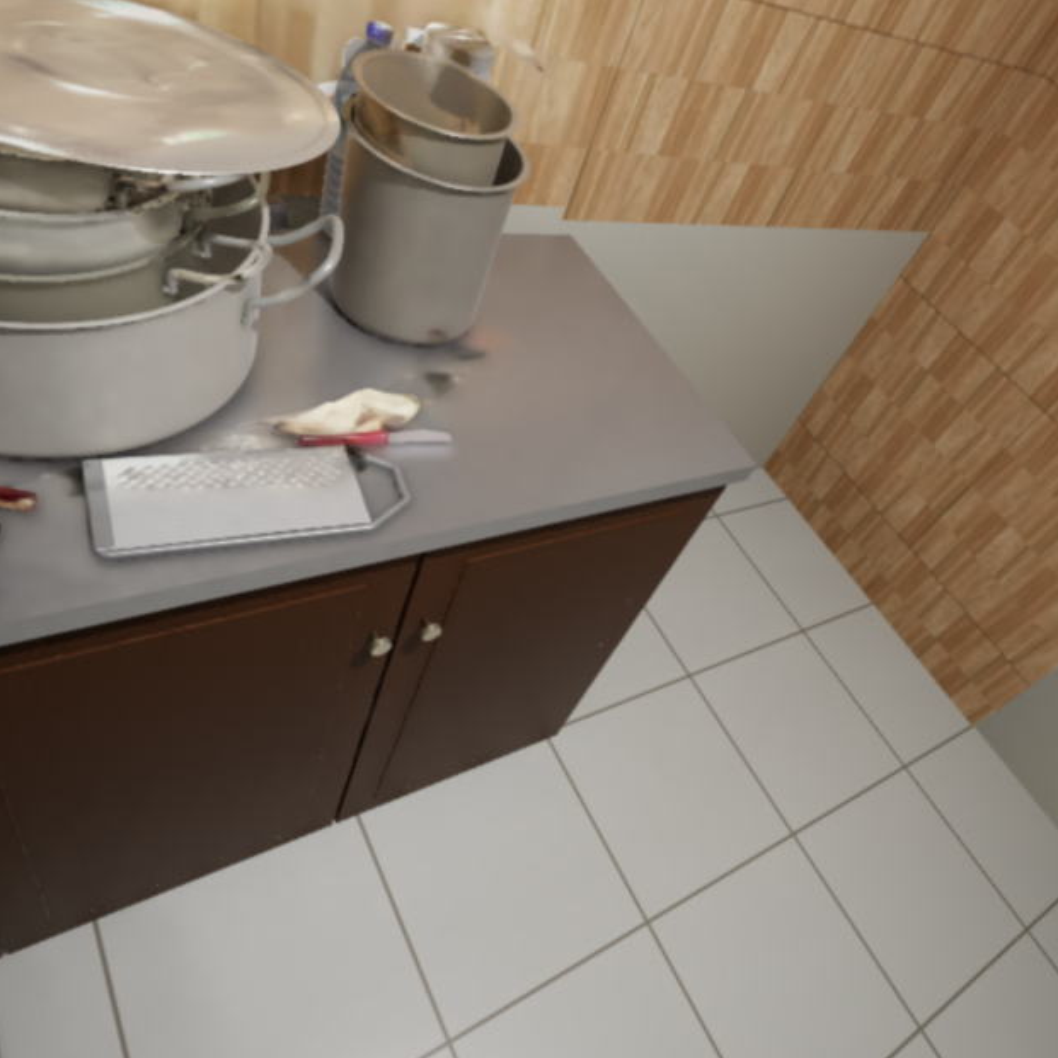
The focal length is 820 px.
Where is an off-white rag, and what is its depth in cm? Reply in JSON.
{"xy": [392, 408], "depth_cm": 90.3}
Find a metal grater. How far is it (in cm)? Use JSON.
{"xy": [176, 484], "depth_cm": 74.9}
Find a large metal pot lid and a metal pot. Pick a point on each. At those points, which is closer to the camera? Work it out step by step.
Large metal pot lid: at (58, 80), depth ≈ 64.7 cm
Metal pot: at (401, 258), depth ≈ 90.6 cm
Depths: 64.7 < 90.6
Closer: large metal pot lid
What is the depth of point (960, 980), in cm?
164.0
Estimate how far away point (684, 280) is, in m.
1.63
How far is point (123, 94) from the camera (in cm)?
66.6
